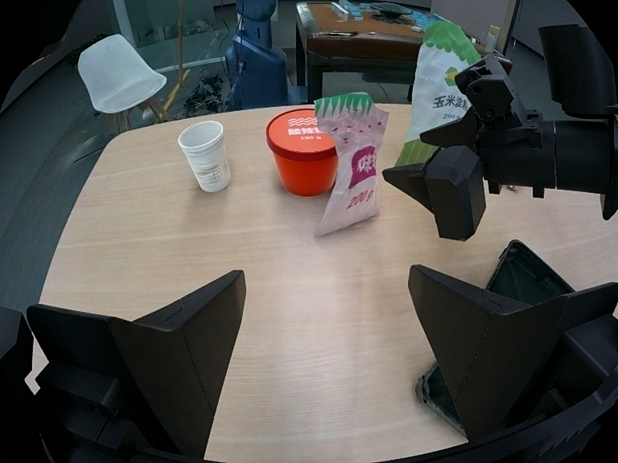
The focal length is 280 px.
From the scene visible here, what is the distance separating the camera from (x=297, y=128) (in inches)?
15.45

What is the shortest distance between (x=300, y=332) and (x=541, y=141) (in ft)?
1.016

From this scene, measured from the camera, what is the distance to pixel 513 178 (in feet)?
0.601

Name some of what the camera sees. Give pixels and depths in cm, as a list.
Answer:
- round tub (306, 178): 40.3 cm
- white cup (209, 168): 41.1 cm

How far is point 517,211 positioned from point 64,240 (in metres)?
0.853

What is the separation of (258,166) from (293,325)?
0.289m

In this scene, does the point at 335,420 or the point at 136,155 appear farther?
the point at 136,155

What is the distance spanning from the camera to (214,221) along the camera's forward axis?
0.419 m

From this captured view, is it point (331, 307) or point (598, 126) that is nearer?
point (598, 126)

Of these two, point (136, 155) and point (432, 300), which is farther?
point (136, 155)

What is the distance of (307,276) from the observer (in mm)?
366

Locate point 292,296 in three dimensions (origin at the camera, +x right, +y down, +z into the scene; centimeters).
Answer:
(-2.1, 8.1, 34.9)

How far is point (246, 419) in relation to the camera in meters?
0.259

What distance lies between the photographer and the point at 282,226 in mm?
413

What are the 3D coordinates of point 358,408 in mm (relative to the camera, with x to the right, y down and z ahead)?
(54, 195, 267)

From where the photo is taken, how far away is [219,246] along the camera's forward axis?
15.45 inches

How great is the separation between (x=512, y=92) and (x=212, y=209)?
41.7 cm

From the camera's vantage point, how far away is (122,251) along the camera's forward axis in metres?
0.385
